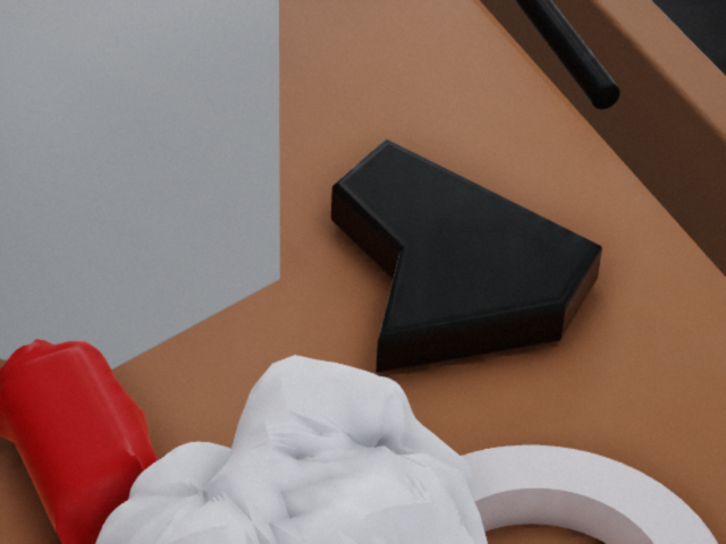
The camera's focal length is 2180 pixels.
**Guess how far the black rod located at (550, 25) is from the lens. [inches] Roughly is fine. Don't use digits.**
twenty-four inches

**How far off is the black angular block located at (420, 226) from the black rod located at (550, 25) in inches? Roughly is fine. Don't use digits.**
four inches

**Give the depth of the black angular block located at (420, 226) relative to the camera. [inches] Roughly is fine. Don't use digits.**
twenty-one inches

**Who's farther from the camera here, the spot at (159, 529) or the spot at (589, 0)?**
the spot at (589, 0)

**How far away from the viewer does the spot at (298, 475) sit in inches? Roughly is fine. Don't use digits.**
seventeen inches

**Distance from camera to the spot at (380, 214) minus distance to the spot at (258, 399): what is it in inches? Roughly is fine. Don't use digits.**
four inches

